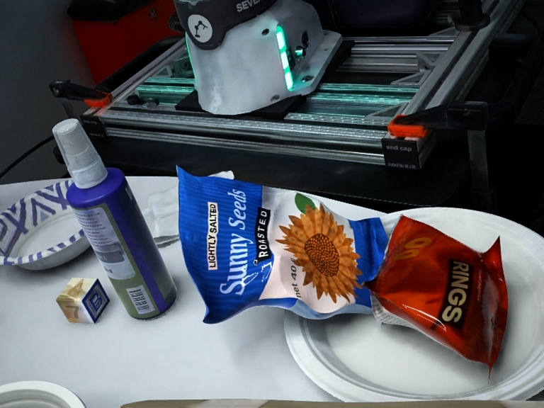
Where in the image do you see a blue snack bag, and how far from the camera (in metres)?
(240, 267), 0.481 metres

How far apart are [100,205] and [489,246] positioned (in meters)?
0.324

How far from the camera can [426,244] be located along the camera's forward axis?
49.4 cm

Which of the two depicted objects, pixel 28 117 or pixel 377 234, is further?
pixel 28 117

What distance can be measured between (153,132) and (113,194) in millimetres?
355

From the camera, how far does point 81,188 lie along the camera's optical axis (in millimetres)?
519

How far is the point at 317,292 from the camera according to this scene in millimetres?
488

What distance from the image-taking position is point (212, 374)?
1.686 ft

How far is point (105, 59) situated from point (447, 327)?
2.108 m

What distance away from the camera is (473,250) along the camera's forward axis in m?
0.487

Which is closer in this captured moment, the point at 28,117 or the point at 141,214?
the point at 141,214

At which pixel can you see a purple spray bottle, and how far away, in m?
(131, 270), 0.551 m

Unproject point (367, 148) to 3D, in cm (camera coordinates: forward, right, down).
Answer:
(68.3, 10.2, -5.9)

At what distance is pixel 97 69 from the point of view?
237.5 cm

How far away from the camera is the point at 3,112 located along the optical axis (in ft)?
7.142

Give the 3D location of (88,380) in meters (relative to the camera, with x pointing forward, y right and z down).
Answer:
(0.543, -0.155, 0.149)

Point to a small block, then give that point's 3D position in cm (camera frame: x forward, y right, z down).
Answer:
[86,299], at (58.9, -17.0, 8.7)

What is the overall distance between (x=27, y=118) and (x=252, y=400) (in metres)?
2.069

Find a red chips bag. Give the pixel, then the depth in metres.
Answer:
[444, 306], 0.437 metres

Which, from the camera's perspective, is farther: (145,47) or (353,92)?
(145,47)

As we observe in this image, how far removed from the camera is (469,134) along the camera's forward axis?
24.72 inches
